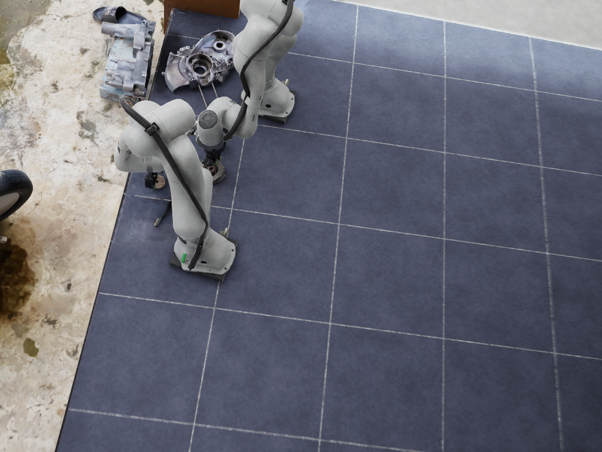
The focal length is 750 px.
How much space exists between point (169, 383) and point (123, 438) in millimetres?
229

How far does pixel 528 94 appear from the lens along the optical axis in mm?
3392

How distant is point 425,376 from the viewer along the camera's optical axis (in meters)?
2.663

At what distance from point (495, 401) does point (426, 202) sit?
0.828 metres

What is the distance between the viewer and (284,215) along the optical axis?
292.0 centimetres

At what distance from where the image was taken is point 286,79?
10.693ft

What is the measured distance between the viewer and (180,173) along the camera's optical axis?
2.235m

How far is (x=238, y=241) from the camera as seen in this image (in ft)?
9.309

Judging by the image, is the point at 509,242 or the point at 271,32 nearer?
the point at 271,32

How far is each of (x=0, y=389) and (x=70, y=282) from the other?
0.460 metres

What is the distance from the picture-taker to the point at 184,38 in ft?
10.833

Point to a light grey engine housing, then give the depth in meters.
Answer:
[132,72], 3.179 meters

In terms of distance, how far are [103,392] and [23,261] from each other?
2.294 feet

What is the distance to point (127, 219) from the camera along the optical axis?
282.5 cm

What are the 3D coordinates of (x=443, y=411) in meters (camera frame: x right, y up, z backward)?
(0.494, -0.643, -2.608)

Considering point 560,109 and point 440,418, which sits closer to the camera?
point 440,418

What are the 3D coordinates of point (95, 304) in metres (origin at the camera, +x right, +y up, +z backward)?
(-0.722, -0.276, -2.642)

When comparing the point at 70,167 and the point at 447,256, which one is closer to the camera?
the point at 447,256
